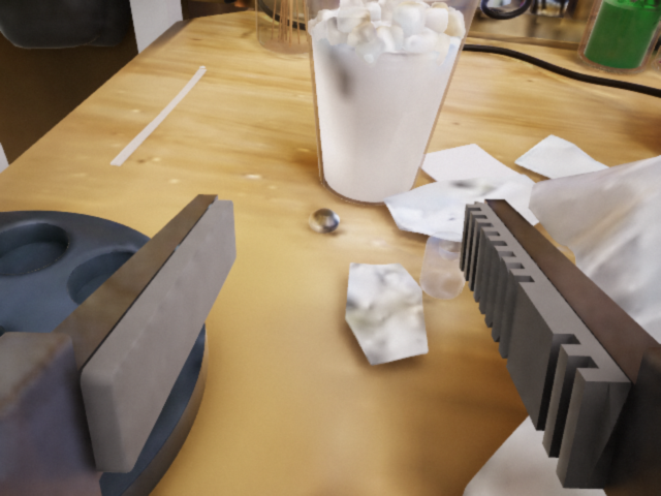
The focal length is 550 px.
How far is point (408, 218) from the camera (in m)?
0.308
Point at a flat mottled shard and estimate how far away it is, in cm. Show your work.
Location: (390, 289)
Endpoints: (345, 315), (423, 307)
Size in pixels = √((423 − 345)² + (315 − 307)²) = 78 px
Real size ≈ 3.6 cm
Distance from the camera = focal length × real size ÷ size in pixels = 550 × 3.6 ÷ 78 = 25.4 cm
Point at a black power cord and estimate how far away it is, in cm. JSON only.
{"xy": [552, 66], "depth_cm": 49.6}
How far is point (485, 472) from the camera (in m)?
0.174
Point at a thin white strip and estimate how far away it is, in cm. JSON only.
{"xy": [159, 118], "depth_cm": 39.6}
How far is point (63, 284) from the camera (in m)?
0.240
